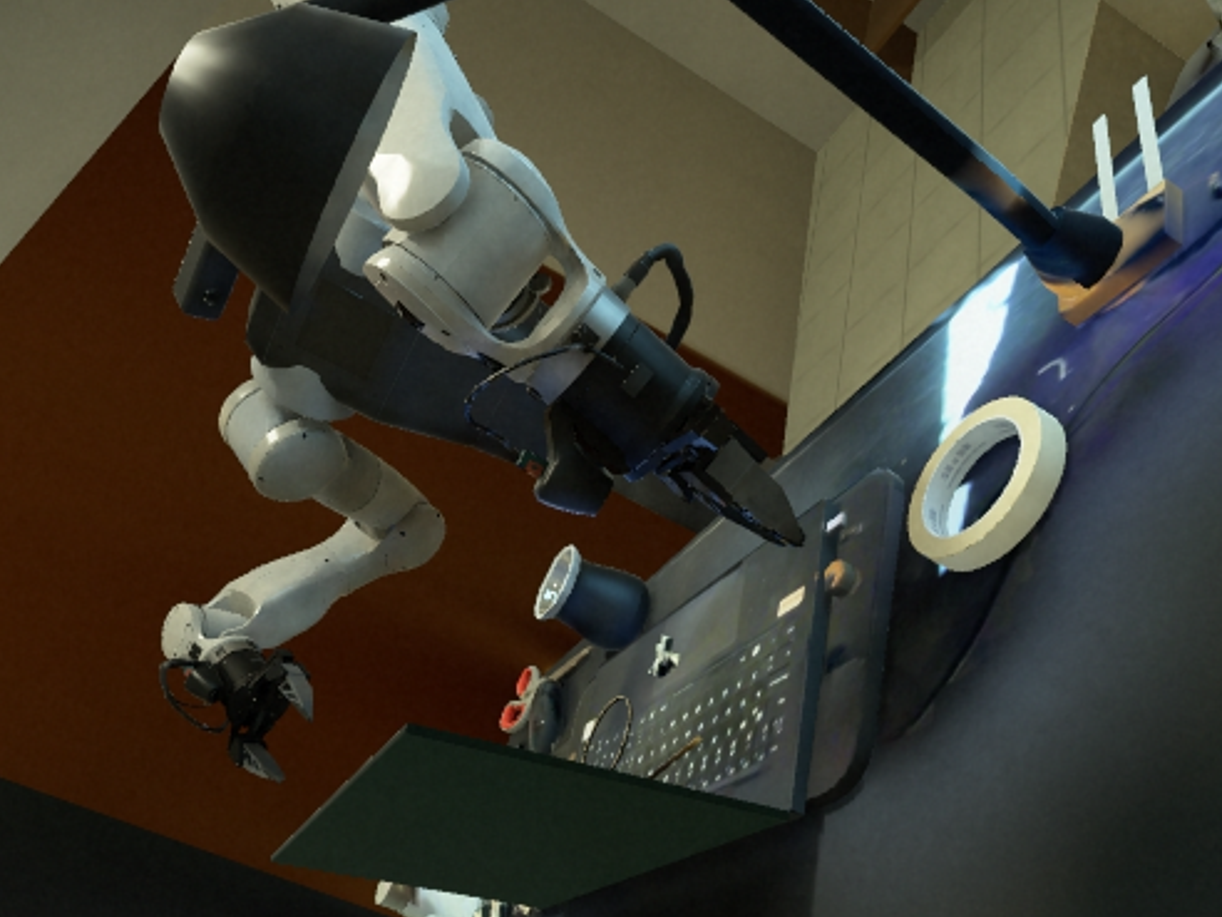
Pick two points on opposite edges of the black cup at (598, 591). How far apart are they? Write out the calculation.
Actual span: about 7.7 cm
Edges: (578, 634), (611, 566)
Apparent span = sqrt((611 - 578)^2 + (634 - 566)^2) = 76 px
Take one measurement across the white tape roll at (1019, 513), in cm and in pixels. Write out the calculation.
Actual span: about 10.0 cm
Edges: (936, 561), (1038, 407)
Apparent span = sqrt((1038 - 936)^2 + (561 - 407)^2) = 185 px
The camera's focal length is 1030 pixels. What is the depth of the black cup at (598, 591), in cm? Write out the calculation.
Distance from the camera = focal length * actual span / apparent span = 1030 * 7.7 / 76 = 104.4 cm
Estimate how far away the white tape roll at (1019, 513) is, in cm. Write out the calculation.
Distance from the camera = focal length * actual span / apparent span = 1030 * 10.0 / 185 = 55.7 cm
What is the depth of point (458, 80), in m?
0.597
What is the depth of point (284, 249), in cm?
37.7
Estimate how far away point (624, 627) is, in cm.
103.4
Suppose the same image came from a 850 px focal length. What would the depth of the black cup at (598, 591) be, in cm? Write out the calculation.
Distance from the camera = focal length * actual span / apparent span = 850 * 7.7 / 76 = 86.1 cm
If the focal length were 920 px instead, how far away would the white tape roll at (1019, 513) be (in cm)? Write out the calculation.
Distance from the camera = focal length * actual span / apparent span = 920 * 10.0 / 185 = 49.7 cm
